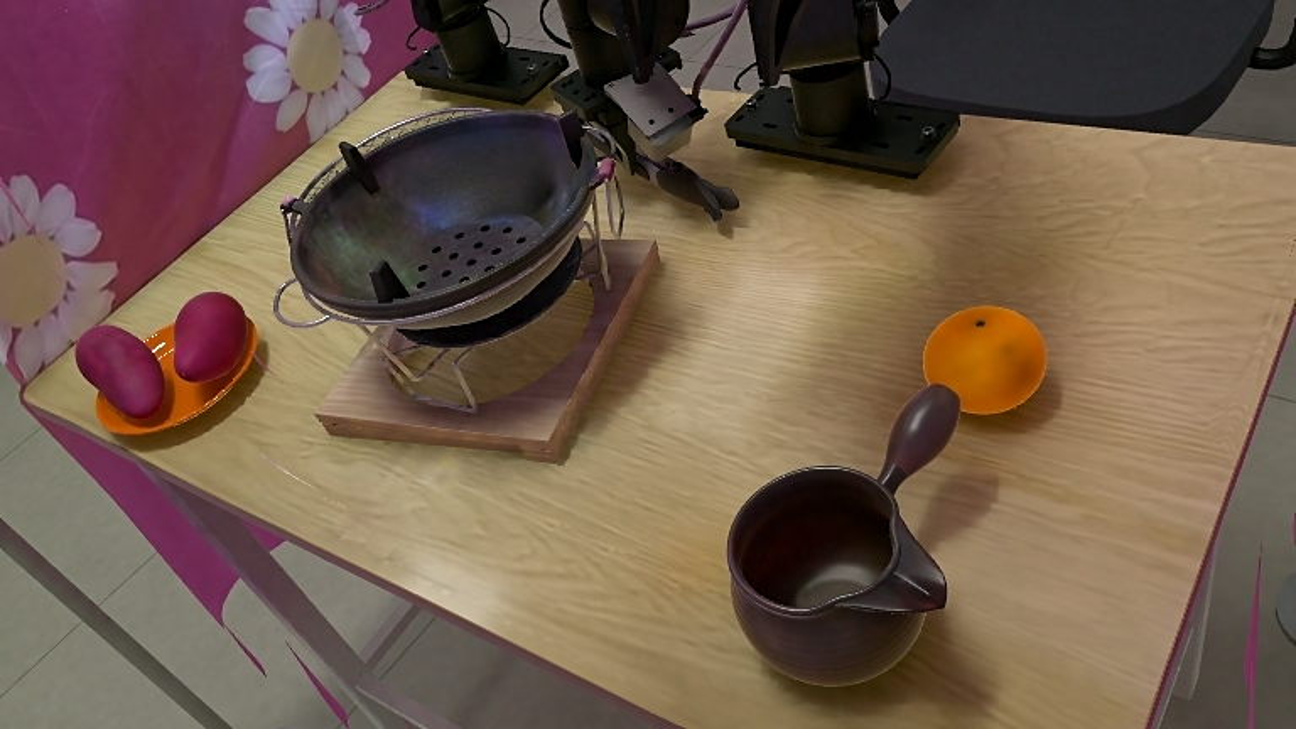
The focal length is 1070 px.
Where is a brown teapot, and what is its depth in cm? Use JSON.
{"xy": [820, 599], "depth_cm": 63.4}
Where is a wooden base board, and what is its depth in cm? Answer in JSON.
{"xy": [365, 397], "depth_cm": 84.9}
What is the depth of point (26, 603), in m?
1.931
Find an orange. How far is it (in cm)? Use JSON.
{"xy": [972, 367], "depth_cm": 66.5}
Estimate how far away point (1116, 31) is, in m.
1.437
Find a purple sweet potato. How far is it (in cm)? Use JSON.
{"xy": [100, 360], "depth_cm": 92.4}
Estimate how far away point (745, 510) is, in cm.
59.6
